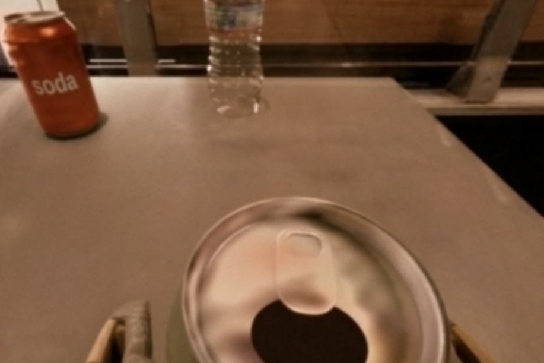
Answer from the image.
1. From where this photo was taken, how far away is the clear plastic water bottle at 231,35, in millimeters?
about 324 mm
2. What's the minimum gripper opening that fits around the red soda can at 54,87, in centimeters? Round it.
about 7 cm
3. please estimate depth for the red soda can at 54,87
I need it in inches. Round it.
about 12 in
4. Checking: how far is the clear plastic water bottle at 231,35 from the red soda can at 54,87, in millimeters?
about 187 mm
